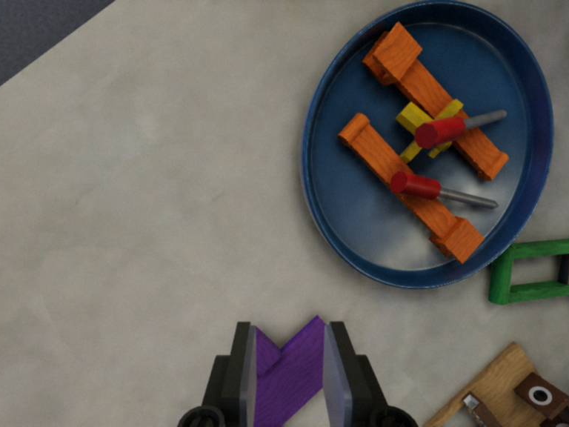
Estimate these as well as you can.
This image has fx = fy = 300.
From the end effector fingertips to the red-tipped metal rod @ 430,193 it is 19 centimeters.
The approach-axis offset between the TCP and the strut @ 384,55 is 15 centimeters.
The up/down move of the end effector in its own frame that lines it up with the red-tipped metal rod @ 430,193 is 5 centimeters up.
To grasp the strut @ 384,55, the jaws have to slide right.
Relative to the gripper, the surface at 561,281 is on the right.
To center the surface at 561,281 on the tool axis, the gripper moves 32 centimeters right and 7 centimeters down.
